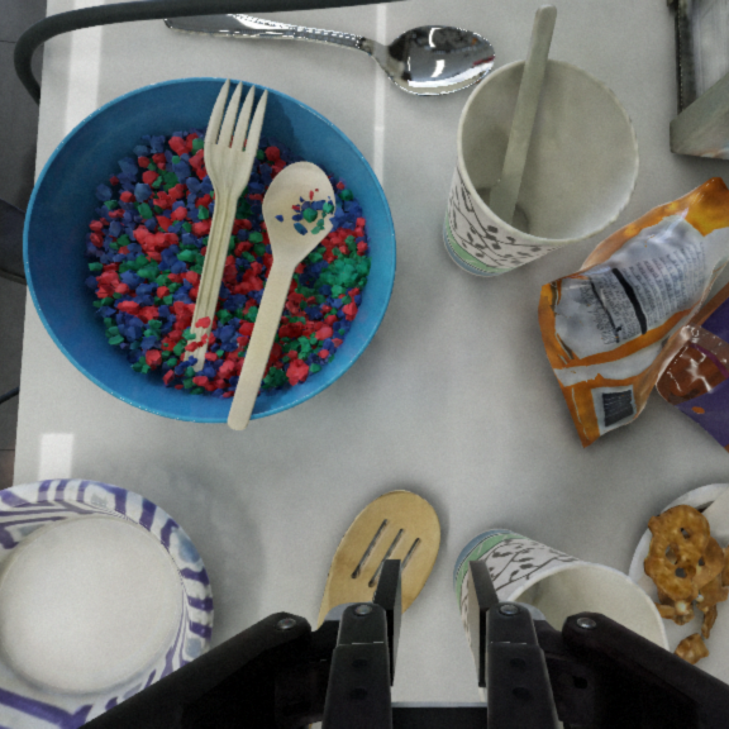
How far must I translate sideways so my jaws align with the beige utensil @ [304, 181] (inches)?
2.8 in to the left, more or less.
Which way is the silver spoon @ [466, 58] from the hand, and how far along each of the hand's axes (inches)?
Move 0.9 in to the right, 11.4 in up and 5.7 in forward.
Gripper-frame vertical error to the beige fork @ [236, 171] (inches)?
The up/down offset of the beige fork @ [236, 171] from the tool axis, in the gripper's own frame, is 7.0 in up.
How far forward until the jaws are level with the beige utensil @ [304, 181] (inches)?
3.7 in forward.
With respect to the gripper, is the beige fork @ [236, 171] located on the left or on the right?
Left.
